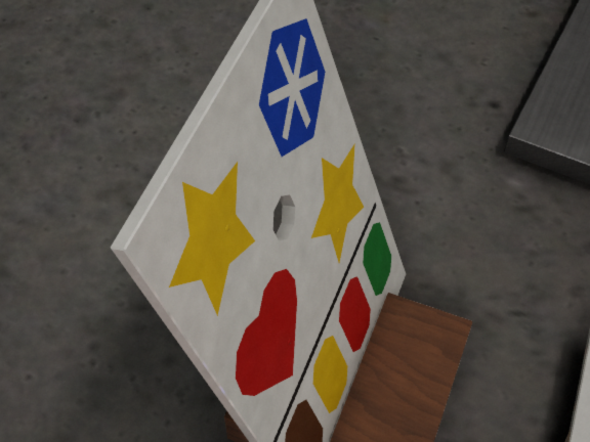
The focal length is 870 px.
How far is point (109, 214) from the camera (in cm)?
26.5
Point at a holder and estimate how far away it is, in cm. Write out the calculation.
Pixel: (394, 400)
Opposite edges: (359, 366), (448, 397)
Span in the image = sqrt((448 - 359)^2 + (397 - 366)^2) = 94 px
Real span ≈ 2.2 cm
Depth = focal length * real span / span in the image = 870 * 2.2 / 94 = 20.4 cm
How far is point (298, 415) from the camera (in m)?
0.190
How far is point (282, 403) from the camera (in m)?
0.182
